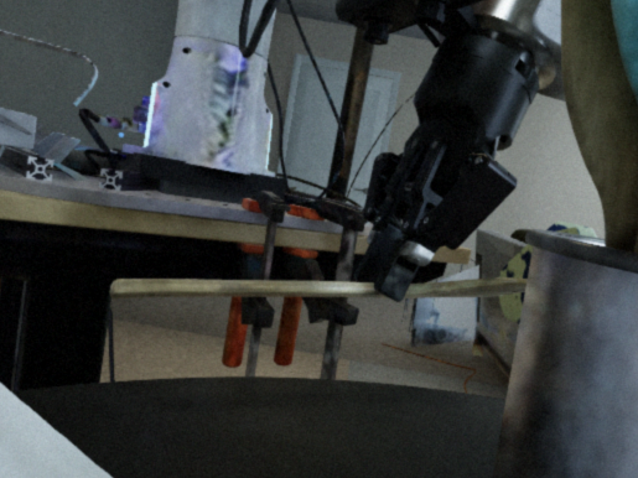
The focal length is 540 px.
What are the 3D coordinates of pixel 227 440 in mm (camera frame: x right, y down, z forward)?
(-56, 124, 336)

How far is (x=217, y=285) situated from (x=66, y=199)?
0.26 metres

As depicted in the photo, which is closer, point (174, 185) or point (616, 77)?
point (616, 77)

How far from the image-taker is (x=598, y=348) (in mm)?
146

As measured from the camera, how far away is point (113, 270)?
561 millimetres

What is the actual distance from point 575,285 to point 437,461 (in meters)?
0.23

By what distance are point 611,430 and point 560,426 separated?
1.7 centimetres

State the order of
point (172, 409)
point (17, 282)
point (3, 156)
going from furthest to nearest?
1. point (17, 282)
2. point (3, 156)
3. point (172, 409)

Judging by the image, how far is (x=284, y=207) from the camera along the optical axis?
51.4cm

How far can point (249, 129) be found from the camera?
655 millimetres

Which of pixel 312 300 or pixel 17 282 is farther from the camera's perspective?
pixel 17 282

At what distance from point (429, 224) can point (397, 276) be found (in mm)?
44

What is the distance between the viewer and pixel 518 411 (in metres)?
0.18

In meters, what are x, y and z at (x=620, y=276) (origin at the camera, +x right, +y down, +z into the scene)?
(0.082, 0.010, 0.142)

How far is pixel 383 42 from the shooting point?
0.37 metres

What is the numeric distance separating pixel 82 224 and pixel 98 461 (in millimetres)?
268

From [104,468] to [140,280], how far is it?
0.10 m

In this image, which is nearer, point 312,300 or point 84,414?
point 84,414

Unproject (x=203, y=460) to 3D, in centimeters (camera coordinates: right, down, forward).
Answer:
(-6.4, 12.5, 31.0)

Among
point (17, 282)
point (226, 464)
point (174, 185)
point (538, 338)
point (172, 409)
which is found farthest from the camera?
point (17, 282)

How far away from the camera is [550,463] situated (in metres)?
0.16

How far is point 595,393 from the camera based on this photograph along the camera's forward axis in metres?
0.15

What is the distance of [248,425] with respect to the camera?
1.180ft
